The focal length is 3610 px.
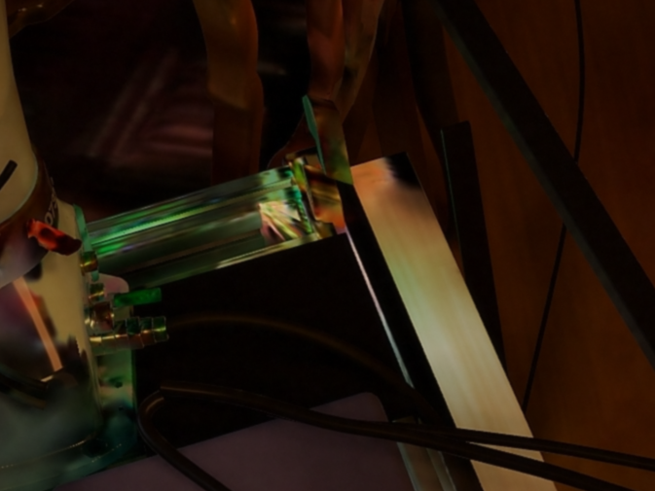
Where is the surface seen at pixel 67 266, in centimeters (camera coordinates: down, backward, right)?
(1.4, -233.2, -16.8)

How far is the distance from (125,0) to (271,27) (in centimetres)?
14.4

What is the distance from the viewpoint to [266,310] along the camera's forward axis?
2402 mm

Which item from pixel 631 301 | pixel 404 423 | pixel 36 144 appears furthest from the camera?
pixel 36 144

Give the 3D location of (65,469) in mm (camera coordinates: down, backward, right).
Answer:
(143, -2307, -168)

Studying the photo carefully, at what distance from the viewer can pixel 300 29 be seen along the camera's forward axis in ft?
10.304

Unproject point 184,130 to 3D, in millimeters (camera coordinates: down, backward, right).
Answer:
(-98, -3067, -122)

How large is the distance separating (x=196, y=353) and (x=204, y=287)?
6.1 centimetres

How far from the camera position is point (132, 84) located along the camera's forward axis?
312.0 centimetres

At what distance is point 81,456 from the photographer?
2.314 meters

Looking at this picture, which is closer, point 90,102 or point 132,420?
point 132,420

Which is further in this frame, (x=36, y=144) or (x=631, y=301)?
(x=36, y=144)

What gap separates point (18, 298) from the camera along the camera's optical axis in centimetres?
230.0

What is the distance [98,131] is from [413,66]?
398 mm

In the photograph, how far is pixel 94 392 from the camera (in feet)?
7.619

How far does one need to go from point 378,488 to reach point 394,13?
1.043 metres

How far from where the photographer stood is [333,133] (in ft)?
8.046

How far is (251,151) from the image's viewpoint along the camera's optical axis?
282.7 centimetres

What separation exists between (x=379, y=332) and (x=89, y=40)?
0.865 m

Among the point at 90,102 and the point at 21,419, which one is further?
the point at 90,102

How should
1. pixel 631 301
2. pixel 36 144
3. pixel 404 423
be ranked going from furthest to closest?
pixel 36 144 > pixel 404 423 > pixel 631 301

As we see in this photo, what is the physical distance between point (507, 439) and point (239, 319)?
0.665 ft

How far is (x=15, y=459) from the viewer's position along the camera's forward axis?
2313 millimetres
